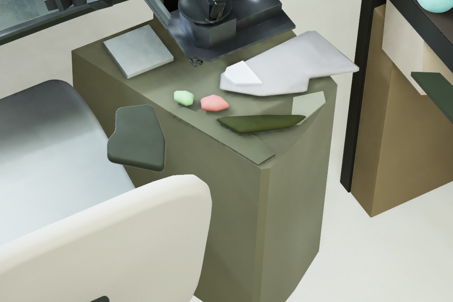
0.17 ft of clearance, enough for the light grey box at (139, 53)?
No.
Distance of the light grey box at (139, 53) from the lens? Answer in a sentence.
The light grey box at (139, 53) has a depth from the camera of 12.7 ft.
